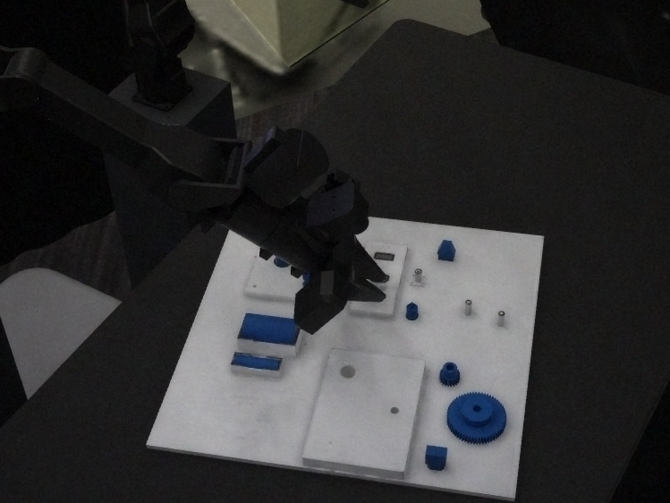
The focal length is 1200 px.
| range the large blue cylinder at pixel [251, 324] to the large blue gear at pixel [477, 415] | 0.27m. |
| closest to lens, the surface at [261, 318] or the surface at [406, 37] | The surface at [261, 318]. |
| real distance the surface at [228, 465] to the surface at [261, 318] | 0.18m. |
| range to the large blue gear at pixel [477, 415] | 1.25m. |
